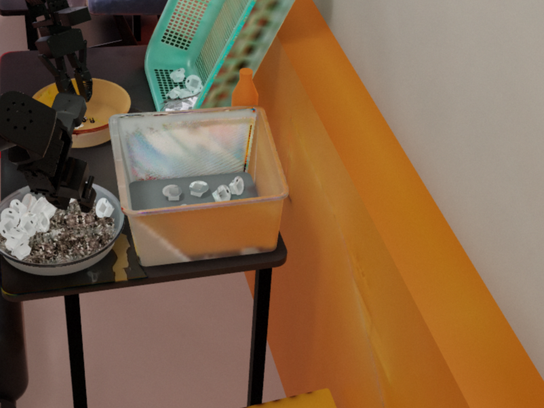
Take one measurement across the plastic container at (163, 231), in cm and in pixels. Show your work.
Physical size ≈ 29.1 cm
Edges: (118, 191), (283, 172)
Size in pixels = √((283 − 118)² + (191 − 172)²) = 166 px
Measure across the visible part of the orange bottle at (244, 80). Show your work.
Physical size ≈ 7.4 cm
Edges: (244, 67), (244, 105)
Size in pixels = 105 − 67 = 38 px
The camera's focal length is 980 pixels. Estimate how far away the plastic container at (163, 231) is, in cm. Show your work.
Depth = focal length × physical size / size in pixels = 980 × 29.1 / 166 = 171.8 cm
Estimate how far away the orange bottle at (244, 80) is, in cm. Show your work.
Depth = focal length × physical size / size in pixels = 980 × 7.4 / 38 = 190.8 cm
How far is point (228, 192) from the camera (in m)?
1.896
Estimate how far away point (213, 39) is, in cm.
221.9
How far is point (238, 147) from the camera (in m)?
1.951
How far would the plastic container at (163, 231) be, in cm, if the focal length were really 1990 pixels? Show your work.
Depth = focal length × physical size / size in pixels = 1990 × 29.1 / 166 = 348.8 cm
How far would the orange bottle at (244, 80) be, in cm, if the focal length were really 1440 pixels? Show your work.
Depth = focal length × physical size / size in pixels = 1440 × 7.4 / 38 = 280.4 cm
